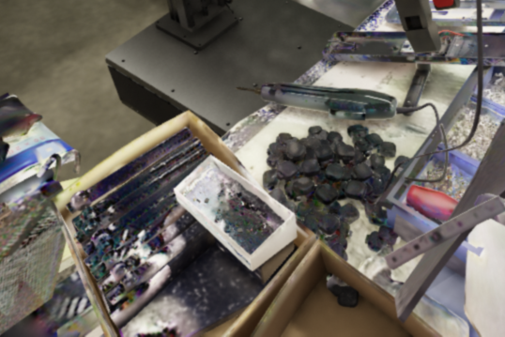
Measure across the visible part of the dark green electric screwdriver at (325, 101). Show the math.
True size: about 22.8 cm
Endpoints: (261, 96), (395, 107)
Size in pixels = sqrt((395 - 261)^2 + (107 - 96)^2) = 134 px
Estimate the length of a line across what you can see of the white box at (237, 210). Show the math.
True size: about 8.2 cm
Endpoints: (214, 235), (259, 188)
Size in pixels = sqrt((259 - 214)^2 + (235 - 188)^2) = 65 px
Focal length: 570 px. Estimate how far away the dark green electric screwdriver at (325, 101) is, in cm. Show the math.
Depth = focal length * true size / size in pixels = 570 * 22.8 / 134 = 97.0 cm
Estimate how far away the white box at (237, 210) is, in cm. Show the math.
Depth = focal length * true size / size in pixels = 570 * 8.2 / 65 = 71.9 cm
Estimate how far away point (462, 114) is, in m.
0.87
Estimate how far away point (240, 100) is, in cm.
145.5
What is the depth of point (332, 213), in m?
0.81
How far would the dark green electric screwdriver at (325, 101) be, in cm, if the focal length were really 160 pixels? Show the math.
Depth = focal length * true size / size in pixels = 160 * 22.8 / 134 = 27.2 cm
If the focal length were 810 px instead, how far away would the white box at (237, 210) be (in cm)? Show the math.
Depth = focal length * true size / size in pixels = 810 * 8.2 / 65 = 102.2 cm
